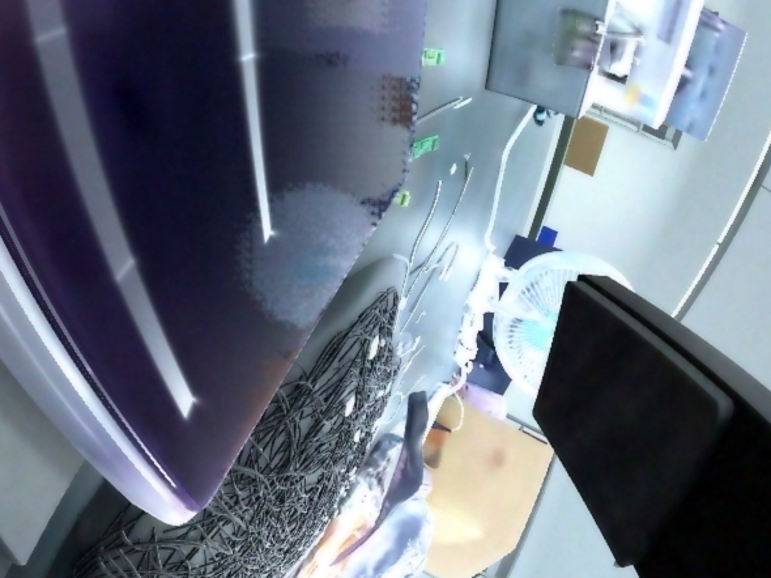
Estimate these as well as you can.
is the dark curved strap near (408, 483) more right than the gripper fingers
Yes.

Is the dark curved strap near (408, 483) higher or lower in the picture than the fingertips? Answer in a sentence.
The dark curved strap near (408, 483) is lower in the picture.

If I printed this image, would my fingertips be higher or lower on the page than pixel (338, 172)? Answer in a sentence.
In the image, the fingertips appear lower than pixel (338, 172).

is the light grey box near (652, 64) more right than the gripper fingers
Yes.

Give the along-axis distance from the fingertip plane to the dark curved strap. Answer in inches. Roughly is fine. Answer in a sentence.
The gripper's remaining advance to be level with the dark curved strap is 11 inches.

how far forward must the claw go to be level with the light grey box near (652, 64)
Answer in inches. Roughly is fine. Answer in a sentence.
The approach-axis offset between the TCP and the light grey box near (652, 64) is 9 inches.

